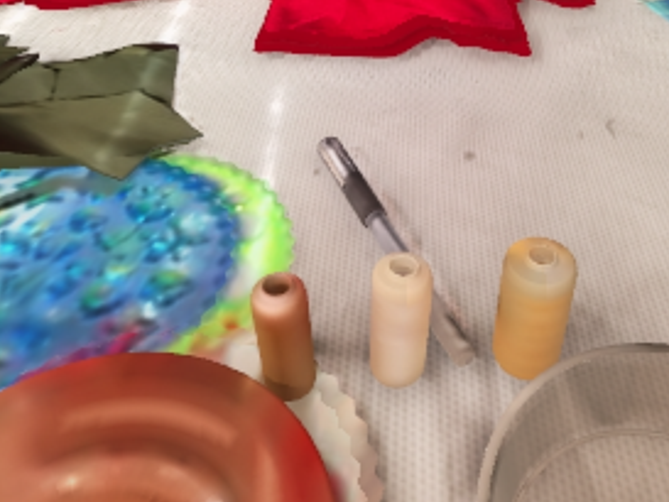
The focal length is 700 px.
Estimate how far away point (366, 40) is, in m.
0.471
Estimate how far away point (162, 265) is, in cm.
30.6
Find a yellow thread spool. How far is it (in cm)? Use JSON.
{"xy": [523, 336], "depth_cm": 24.7}
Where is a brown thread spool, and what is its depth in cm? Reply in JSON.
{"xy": [292, 341], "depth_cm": 23.2}
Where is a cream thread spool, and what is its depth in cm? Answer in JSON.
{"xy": [393, 363], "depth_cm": 24.8}
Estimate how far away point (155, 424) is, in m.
0.238
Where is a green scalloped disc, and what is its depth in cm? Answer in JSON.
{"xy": [263, 233], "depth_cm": 32.5}
